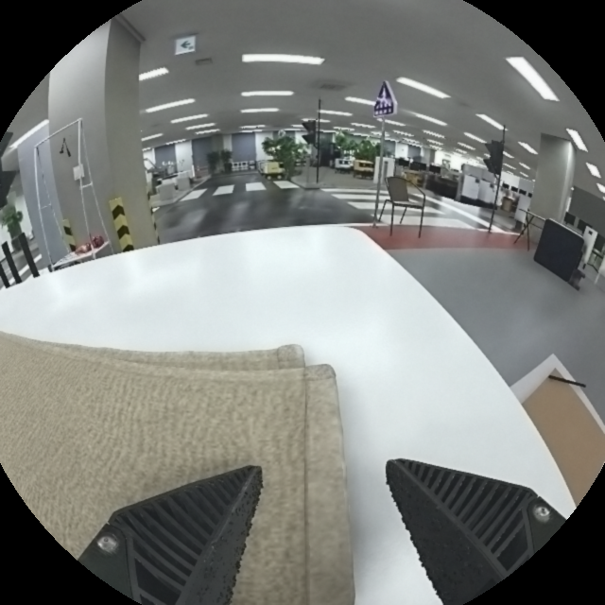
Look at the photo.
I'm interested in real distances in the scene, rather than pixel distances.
Any idea how far point 198,332 is from point 288,307? Roughly is fine.
That's roughly 8 cm.
From where this photo was taken, how far away is point 337,353? Roughly is fine.
Depth: 17 cm.
Estimate the distance that separates point 383,459 and point 345,535. Roughly is fine.
Estimated: 5 cm.
Which has the larger depth value, point 383,459 or point 198,332?
I think point 198,332.
